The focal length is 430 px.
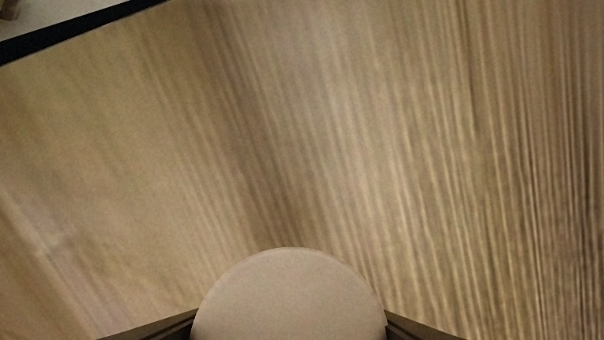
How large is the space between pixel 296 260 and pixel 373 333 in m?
0.017

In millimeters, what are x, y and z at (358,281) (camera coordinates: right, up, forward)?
(9, -18, 67)

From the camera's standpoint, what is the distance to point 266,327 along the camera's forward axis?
0.206ft

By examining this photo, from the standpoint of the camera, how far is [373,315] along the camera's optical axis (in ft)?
0.209

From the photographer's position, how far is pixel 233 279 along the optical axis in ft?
0.222

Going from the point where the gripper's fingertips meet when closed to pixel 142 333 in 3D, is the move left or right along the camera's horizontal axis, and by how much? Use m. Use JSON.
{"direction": "left", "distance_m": 0.016}

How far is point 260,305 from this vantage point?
0.065 metres

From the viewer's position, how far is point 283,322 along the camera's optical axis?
63mm

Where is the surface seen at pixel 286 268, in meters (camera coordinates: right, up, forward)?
(-0.002, -0.016, 0.069)

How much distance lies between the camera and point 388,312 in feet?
0.245

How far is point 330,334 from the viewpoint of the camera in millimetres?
62

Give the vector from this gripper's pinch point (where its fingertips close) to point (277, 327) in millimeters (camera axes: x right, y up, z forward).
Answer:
(0, 9, -28)

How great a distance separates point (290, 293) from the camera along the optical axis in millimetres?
66

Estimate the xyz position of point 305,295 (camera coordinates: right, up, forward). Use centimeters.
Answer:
(0.1, -1.9, 6.6)

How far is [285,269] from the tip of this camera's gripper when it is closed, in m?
0.027

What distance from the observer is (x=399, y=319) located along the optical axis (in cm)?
6.6
